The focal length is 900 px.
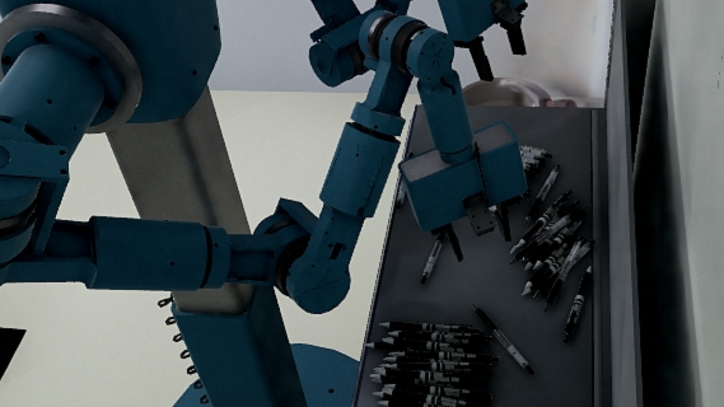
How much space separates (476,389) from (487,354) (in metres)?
0.075

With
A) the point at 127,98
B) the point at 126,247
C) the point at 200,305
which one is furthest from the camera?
the point at 200,305

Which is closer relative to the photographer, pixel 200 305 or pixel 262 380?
pixel 200 305

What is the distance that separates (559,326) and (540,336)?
0.105 feet

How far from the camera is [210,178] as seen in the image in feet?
4.364

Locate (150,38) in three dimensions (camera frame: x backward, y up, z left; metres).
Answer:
(-1.049, 0.192, 0.247)

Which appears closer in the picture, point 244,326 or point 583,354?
point 583,354

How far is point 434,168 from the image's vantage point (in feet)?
3.495

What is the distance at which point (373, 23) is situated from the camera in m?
1.010

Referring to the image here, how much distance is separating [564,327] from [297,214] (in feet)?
1.370

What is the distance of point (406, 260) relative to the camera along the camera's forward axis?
4.502ft

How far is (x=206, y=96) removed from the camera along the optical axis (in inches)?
51.29

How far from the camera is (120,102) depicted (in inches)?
41.05

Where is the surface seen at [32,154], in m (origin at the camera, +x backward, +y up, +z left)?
(-0.844, 0.046, 0.310)

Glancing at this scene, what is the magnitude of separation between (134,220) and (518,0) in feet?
2.234

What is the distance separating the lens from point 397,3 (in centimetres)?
139.6

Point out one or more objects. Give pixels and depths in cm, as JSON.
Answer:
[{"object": "black pen", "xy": [535, 277], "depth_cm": 129.4}]

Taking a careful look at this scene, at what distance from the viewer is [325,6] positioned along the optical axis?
1413 millimetres
